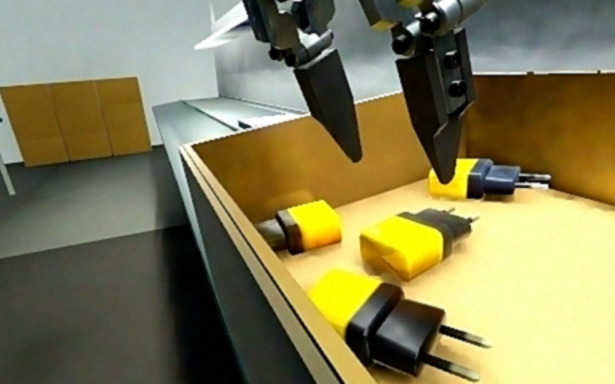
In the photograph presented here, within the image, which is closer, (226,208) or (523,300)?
(226,208)

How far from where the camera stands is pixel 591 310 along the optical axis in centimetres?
16.6

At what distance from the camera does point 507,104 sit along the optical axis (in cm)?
30.0

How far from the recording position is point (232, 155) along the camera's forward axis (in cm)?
25.9

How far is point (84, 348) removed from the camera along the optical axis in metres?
1.362

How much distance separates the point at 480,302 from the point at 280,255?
0.403ft

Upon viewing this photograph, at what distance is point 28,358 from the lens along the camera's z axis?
51.63 inches

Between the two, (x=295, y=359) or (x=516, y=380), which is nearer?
(x=295, y=359)

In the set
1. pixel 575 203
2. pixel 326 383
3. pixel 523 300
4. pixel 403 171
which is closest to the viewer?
pixel 326 383

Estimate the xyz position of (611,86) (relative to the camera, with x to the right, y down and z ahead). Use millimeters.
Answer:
(175, -59, 237)

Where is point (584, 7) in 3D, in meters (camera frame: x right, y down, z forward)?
(0.498, -0.329, 0.752)

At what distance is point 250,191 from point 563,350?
0.200 meters

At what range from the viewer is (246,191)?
0.885 ft

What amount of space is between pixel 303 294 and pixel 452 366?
89 mm

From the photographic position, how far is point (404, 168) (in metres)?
0.325

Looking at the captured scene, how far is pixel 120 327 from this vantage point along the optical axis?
149.0cm

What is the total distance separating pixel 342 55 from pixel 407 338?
1551 millimetres
